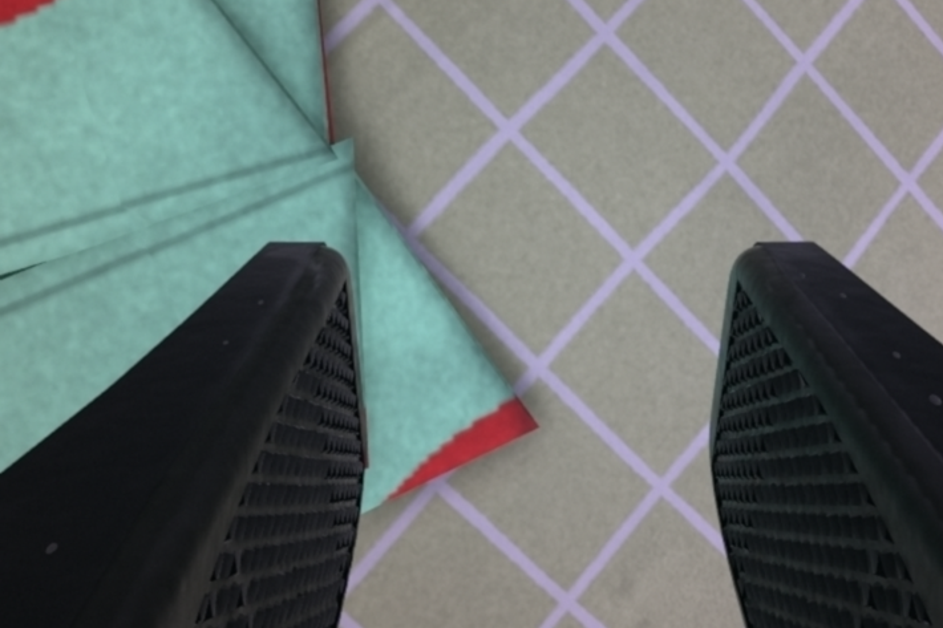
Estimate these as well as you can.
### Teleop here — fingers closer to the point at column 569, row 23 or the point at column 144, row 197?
point at column 144, row 197

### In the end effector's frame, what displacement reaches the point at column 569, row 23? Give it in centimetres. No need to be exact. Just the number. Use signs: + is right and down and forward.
(1, 4, 19)

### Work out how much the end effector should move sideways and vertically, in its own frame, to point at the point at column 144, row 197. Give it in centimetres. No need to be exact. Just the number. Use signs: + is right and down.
(-8, 6)

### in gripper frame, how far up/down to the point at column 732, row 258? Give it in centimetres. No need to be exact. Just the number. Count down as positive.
10

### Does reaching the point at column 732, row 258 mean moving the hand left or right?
right

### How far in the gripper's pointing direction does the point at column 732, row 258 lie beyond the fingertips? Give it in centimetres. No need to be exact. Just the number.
17

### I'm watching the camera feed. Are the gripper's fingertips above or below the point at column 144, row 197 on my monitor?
below

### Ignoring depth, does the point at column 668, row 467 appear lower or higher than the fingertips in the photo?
lower

